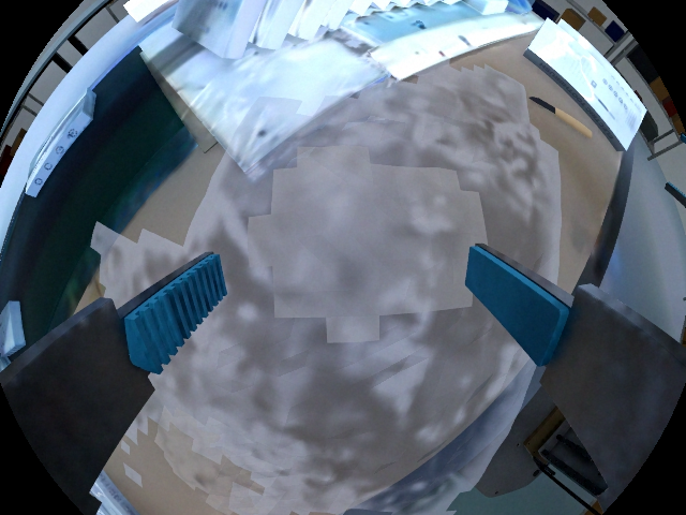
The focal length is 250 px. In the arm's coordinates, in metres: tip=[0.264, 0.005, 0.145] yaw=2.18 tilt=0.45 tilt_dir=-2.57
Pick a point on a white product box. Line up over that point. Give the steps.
White product box: pixel (556, 71)
Spot straight below the gripper: (344, 277)
Error right in the image ≈ 0.311 m
Error up in the image ≈ 0.272 m
Image right, in the arm's axes = (cos(yaw), sin(yaw)) = (cos(2.18), sin(2.18)) = (-0.572, 0.820)
Image up, in the arm's axes = (-sin(yaw), cos(yaw)) = (-0.820, -0.572)
Move = error right × image right + error up × image up = 0.311 × (-0.572, 0.820) + 0.272 × (-0.820, -0.572) = (-0.401, 0.099) m
New position = tip + move = (0.264, 0.005) + (-0.401, 0.099) = (-0.137, 0.104) m
Length of the move = √((-0.401)² + 0.099²) = 0.413 m
Lined up before moving (within 0.02 m)? 0.413 ≥ 0.02, so no
